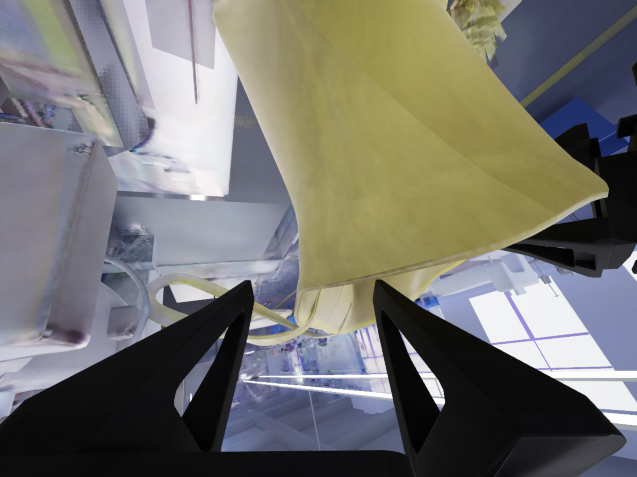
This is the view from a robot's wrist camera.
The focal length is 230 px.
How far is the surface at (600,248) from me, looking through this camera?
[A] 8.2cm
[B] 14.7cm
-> B
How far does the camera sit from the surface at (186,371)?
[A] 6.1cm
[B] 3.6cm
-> A
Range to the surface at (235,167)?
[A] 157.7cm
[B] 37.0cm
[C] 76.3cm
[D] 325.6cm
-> B
